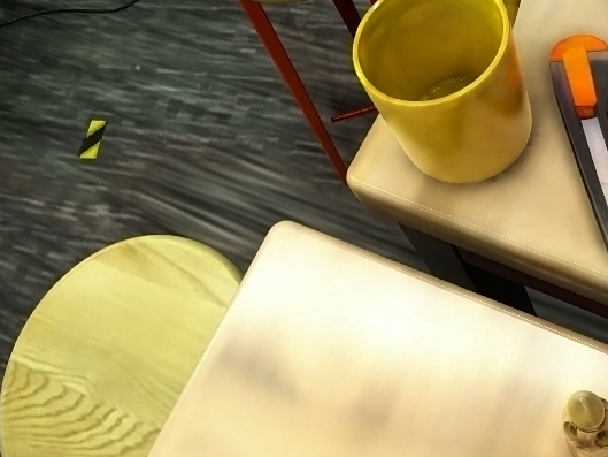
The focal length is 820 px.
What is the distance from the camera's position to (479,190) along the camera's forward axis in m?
0.500

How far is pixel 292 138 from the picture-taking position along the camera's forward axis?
180.3 centimetres

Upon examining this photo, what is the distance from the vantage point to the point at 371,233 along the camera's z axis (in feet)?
5.385

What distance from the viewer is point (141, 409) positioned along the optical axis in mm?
893

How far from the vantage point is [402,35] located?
0.483 meters

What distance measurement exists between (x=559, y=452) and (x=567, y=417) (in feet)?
0.181

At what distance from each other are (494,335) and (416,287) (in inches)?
2.14

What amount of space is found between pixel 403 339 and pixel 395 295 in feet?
0.089

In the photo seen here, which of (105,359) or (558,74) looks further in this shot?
(105,359)

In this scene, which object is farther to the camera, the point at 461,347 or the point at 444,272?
the point at 444,272

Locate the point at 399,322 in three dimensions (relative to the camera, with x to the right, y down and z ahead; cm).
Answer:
(5.6, 5.5, 48.8)

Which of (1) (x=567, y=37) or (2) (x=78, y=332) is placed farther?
(2) (x=78, y=332)

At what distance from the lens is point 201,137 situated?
1.899 m

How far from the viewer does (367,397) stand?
1.568 ft

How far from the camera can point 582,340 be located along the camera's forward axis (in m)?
0.447

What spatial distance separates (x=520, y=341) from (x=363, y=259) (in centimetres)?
10.7

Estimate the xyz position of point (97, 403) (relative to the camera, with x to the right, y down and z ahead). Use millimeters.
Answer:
(-224, 188, 916)

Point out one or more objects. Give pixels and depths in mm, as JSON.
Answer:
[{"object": "yellow mug", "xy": [462, 109], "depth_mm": 424}]
